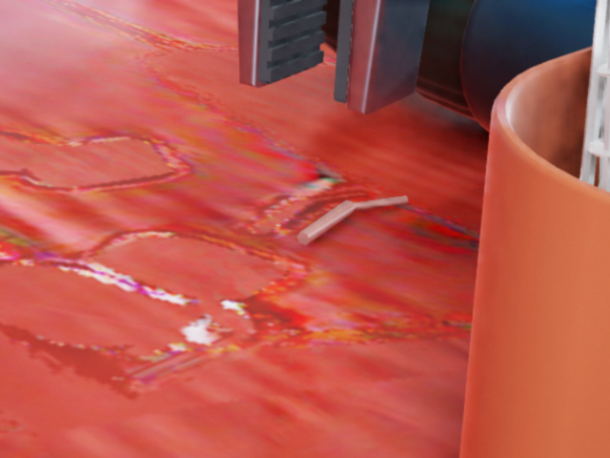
Kindly provide the distance between the pale pink bent rod at (351, 207) and the spot at pixel (586, 83).
Answer:
Around 0.107m, point to point.
Please tell me the depth of the pale pink bent rod at (351, 207) as seen from the camera.
Answer:
0.300m.
If you measured straight from the spot at pixel (509, 375) to the spot at pixel (339, 227) with a ruler, what would you get?
Answer:
Somewhere around 0.126m.
Estimate the distance between the camera and the spot at pixel (509, 375).
Answer:
About 0.173m from the camera.
How far is the spot at pixel (339, 227) from me, looking through this camera?
Answer:
That's 0.297m.
